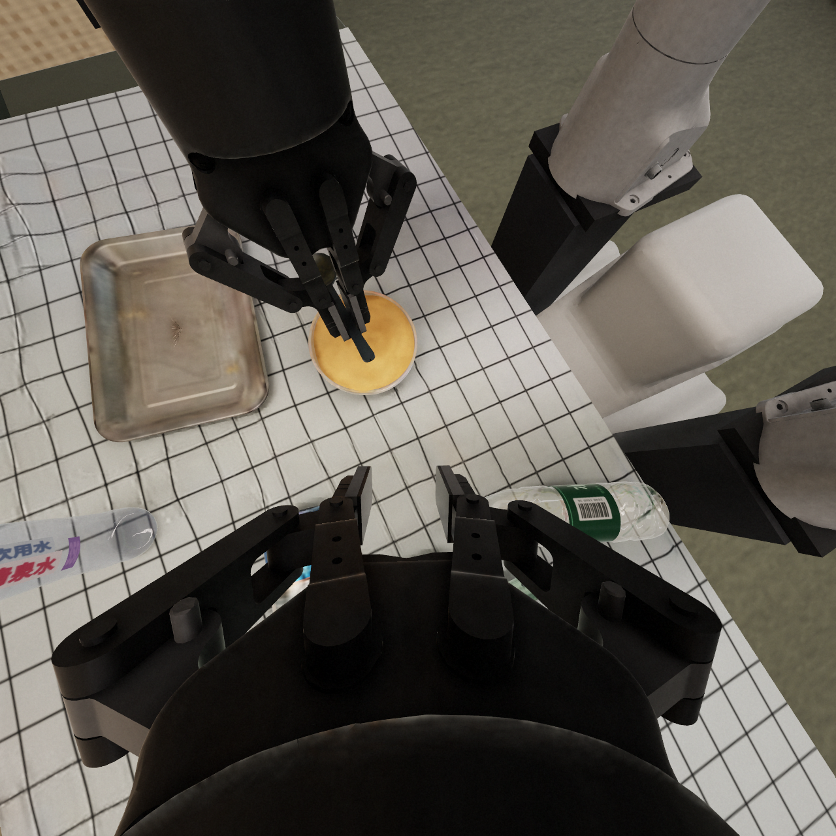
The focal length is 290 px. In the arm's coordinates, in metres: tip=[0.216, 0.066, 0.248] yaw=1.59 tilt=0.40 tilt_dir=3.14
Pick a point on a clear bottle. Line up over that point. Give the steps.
Clear bottle: pixel (33, 550)
Going straight down, the gripper lands at: (400, 480)
Gap right in the picture ≈ -0.260 m
Gap up in the picture ≈ -0.041 m
Picture right, in the arm's axes = (cos(yaw), sin(yaw)) = (cos(1.59), sin(1.59)) = (-0.019, 1.000)
Picture up, in the arm's axes = (-sin(yaw), cos(yaw)) = (-1.000, -0.019)
Move = gap right × picture right + gap up × picture up = -0.260 × (-0.019, 1.000) + (-0.041) × (-1.000, -0.019) = (0.046, -0.259) m
Target = tip + move = (0.216, 0.066) + (0.046, -0.259) = (0.262, -0.193) m
Distance to move = √(0.046² + (-0.259)²) = 0.263 m
Already lined up (within 0.02 m)? 0.263 ≥ 0.02, so no
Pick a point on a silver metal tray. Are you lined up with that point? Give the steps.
Silver metal tray: pixel (172, 340)
Going straight down, the gripper lands at: (400, 480)
Gap right in the picture ≈ -0.277 m
Gap up in the picture ≈ 0.172 m
Picture right, in the arm's axes = (cos(yaw), sin(yaw)) = (cos(1.59), sin(1.59)) = (-0.019, 1.000)
Picture up, in the arm's axes = (-sin(yaw), cos(yaw)) = (-1.000, -0.019)
Move = gap right × picture right + gap up × picture up = -0.277 × (-0.019, 1.000) + 0.172 × (-1.000, -0.019) = (-0.167, -0.280) m
Target = tip + move = (0.216, 0.066) + (-0.167, -0.280) = (0.049, -0.214) m
Distance to move = √((-0.167)² + (-0.280)²) = 0.326 m
Lined up (within 0.02 m)? 0.326 ≥ 0.02, so no
